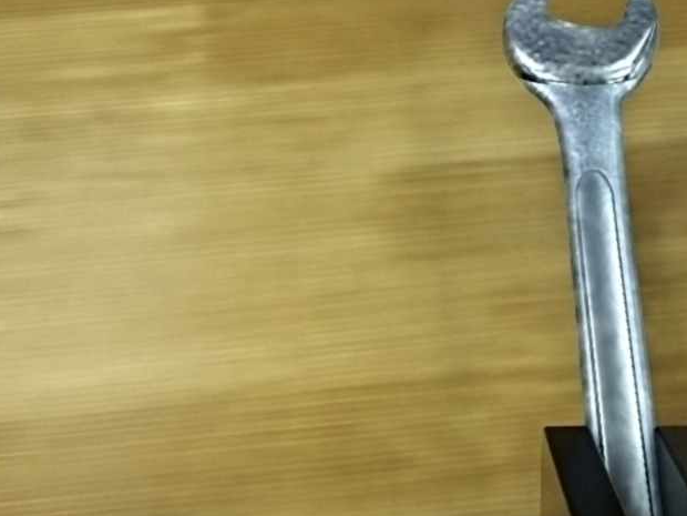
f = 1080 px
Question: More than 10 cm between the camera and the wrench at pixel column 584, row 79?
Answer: Yes.

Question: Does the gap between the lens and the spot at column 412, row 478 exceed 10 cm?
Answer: Yes.

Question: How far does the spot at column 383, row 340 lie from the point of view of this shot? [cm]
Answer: 23 cm.

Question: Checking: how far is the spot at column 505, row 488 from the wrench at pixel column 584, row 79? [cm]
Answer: 8 cm.

